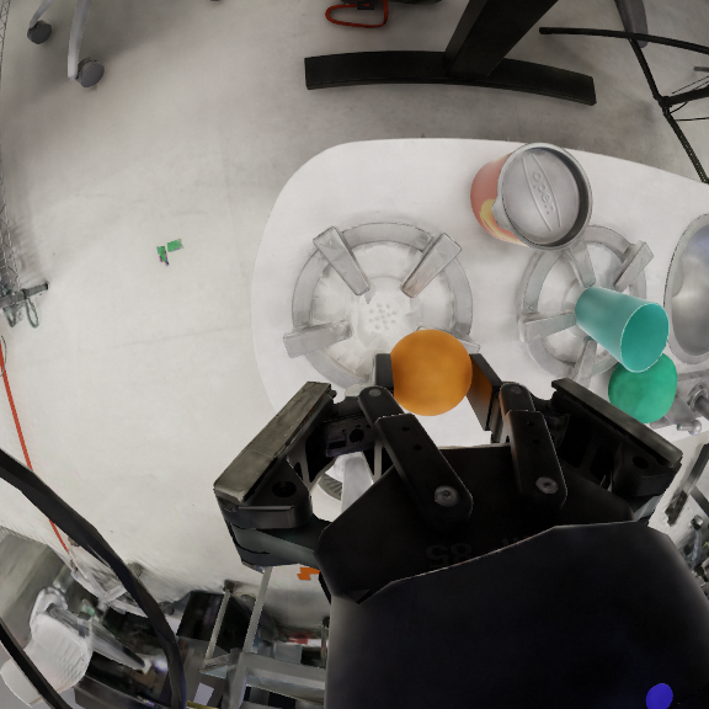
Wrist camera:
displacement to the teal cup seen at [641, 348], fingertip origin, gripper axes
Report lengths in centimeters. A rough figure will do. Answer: 17 cm right, 0 cm up and 3 cm forward
